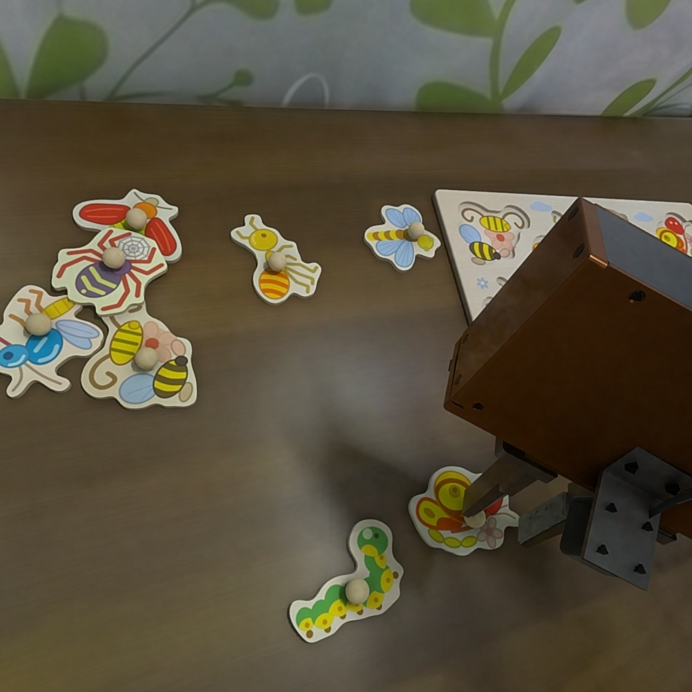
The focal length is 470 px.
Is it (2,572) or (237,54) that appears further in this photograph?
(237,54)

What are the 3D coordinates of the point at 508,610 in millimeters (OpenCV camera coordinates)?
(97, 157, 276)

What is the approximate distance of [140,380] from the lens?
27.1cm

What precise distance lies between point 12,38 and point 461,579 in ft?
1.517

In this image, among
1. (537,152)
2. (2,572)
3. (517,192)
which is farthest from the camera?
(537,152)

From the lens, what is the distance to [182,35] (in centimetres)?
32.5

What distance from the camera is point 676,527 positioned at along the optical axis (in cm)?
19.2

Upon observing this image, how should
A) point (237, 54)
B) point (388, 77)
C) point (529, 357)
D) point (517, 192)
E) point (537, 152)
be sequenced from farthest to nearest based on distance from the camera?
point (537, 152), point (517, 192), point (388, 77), point (237, 54), point (529, 357)

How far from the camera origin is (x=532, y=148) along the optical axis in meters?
0.459

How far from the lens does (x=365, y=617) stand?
25.1cm

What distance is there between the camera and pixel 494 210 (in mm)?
400

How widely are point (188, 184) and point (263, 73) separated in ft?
0.366

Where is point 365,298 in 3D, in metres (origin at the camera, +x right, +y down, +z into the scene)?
(0.014, -0.035, 0.338)

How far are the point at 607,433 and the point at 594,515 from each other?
0.103ft

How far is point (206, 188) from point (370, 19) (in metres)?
0.175

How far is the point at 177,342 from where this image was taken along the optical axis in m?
0.285

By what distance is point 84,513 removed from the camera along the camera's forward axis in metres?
0.240

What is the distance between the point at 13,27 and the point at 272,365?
0.290 m

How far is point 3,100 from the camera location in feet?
1.071

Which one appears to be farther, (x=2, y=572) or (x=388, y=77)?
(x=388, y=77)

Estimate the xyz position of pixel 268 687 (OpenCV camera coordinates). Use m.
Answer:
(-0.038, 0.170, 0.231)

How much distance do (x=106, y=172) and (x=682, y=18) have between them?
0.497 metres
